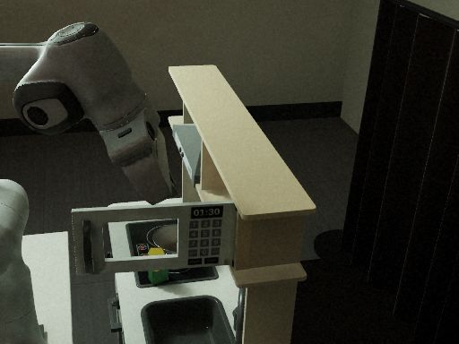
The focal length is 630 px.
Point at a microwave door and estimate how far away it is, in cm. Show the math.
Position in the image: (214, 231)
Opposite edges: (74, 242), (235, 231)
Size in pixels = sqrt((235 - 74)^2 + (242 - 231)^2) = 161 px
Actual size ≈ 26.0 cm
Depth = focal length * actual size / size in pixels = 630 * 26.0 / 161 = 101.7 cm
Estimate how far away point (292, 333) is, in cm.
210.8
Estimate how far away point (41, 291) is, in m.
1.574
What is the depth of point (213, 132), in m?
1.230
